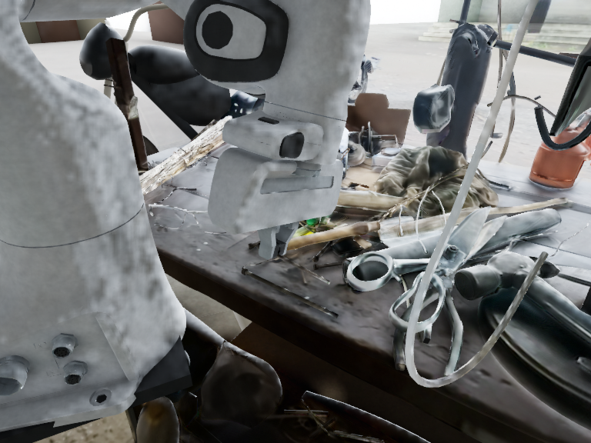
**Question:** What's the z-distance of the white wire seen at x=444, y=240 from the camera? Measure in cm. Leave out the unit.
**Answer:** 8.5

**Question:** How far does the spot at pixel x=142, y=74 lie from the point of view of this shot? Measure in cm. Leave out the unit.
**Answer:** 202.0

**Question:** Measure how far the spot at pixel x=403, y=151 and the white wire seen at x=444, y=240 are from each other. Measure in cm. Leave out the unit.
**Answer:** 67.0

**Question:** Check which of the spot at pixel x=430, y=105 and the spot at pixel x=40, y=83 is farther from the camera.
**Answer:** spot at pixel x=430, y=105

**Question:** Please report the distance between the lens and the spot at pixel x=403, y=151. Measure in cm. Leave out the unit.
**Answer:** 72.1

